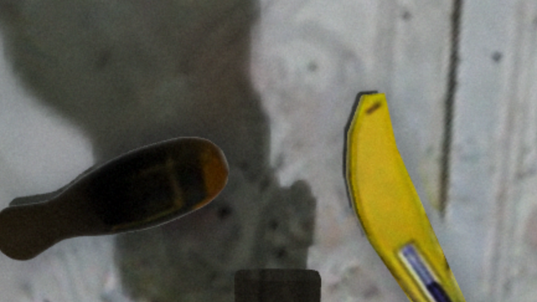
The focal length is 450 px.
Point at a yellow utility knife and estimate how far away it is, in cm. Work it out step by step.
Location: (401, 242)
Edges: (368, 241), (427, 217)
Span in the image = √((427 − 368)² + (241 − 217)²) = 64 px
Actual span ≈ 3.0 cm
Depth = focal length × actual span ÷ span in the image = 450 × 3.0 ÷ 64 = 21.1 cm
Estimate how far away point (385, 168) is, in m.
0.206
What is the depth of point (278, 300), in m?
0.156
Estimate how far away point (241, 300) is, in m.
0.157
